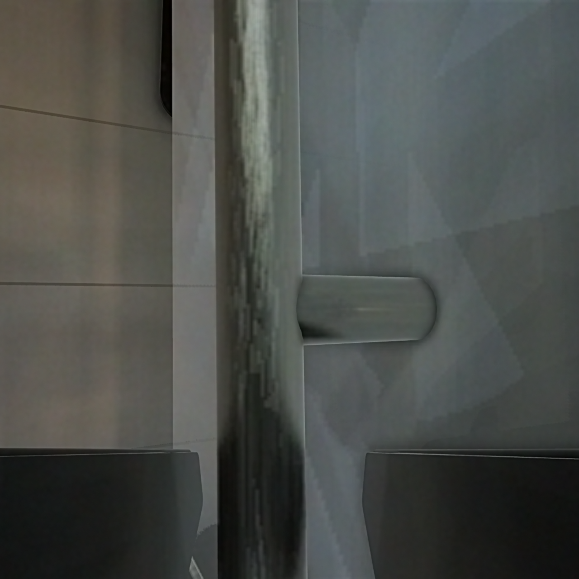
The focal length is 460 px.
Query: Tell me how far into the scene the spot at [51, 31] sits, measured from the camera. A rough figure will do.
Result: 21 in.
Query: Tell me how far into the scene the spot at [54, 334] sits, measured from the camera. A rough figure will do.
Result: 21 in.
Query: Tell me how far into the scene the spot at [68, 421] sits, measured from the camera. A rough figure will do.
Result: 21 in.
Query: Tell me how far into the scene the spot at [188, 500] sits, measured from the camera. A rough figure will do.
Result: 3 in.
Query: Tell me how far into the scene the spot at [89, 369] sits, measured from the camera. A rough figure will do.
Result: 21 in.
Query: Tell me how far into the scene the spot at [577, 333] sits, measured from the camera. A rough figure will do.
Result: 2 in.
